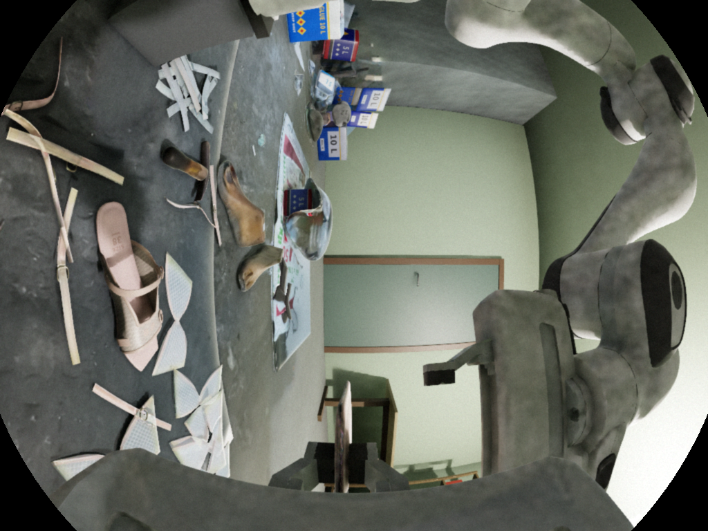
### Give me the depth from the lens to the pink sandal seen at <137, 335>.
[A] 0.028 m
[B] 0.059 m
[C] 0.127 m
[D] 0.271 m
D

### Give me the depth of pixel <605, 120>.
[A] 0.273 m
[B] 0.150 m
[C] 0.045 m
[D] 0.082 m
A

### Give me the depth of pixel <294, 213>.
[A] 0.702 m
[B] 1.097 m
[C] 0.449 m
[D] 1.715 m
B

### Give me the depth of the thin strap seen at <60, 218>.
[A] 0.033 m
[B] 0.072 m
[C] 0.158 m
C

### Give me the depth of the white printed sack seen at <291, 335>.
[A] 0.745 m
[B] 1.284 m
B

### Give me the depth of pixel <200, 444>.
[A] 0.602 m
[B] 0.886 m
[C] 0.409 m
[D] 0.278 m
C

